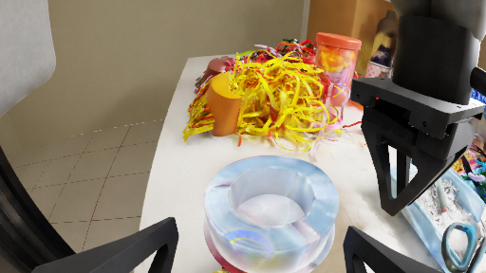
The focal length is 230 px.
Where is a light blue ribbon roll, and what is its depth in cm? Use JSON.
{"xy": [271, 221], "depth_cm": 14.9}
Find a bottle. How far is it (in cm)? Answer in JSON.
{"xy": [382, 53], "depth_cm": 60.7}
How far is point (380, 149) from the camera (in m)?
0.152
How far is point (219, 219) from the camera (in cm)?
11.4
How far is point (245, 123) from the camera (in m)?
0.385
